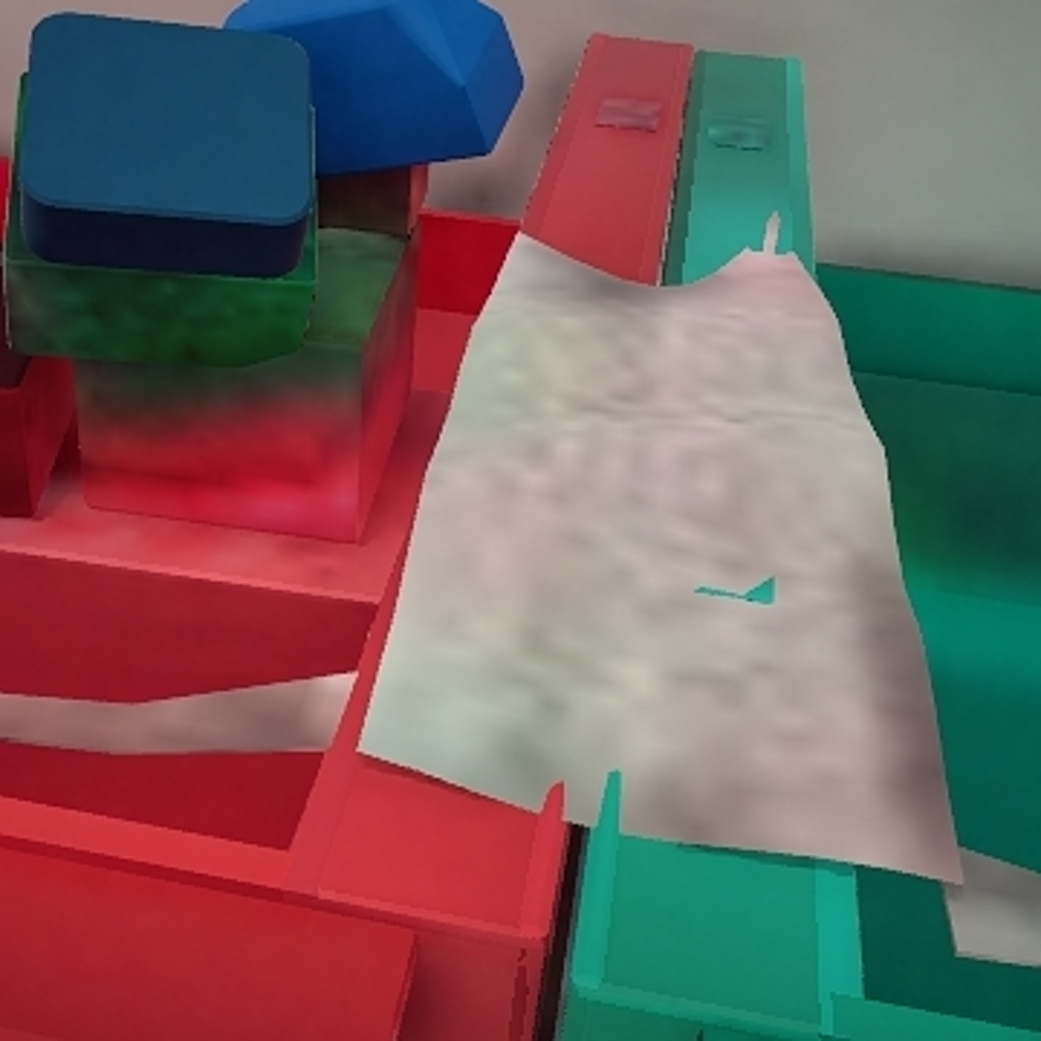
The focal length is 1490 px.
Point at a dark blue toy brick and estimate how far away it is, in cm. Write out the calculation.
Position in the image: (172, 160)
Edges: (154, 363), (175, 23)
Apparent span = sqrt((175 - 154)^2 + (363 - 23)^2) = 341 px
Physical span: about 2.9 cm
Depth = focal length * physical span / apparent span = 1490 * 2.9 / 341 = 12.7 cm
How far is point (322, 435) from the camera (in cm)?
13.8
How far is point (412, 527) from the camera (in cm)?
8.9
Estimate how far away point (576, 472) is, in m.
0.090
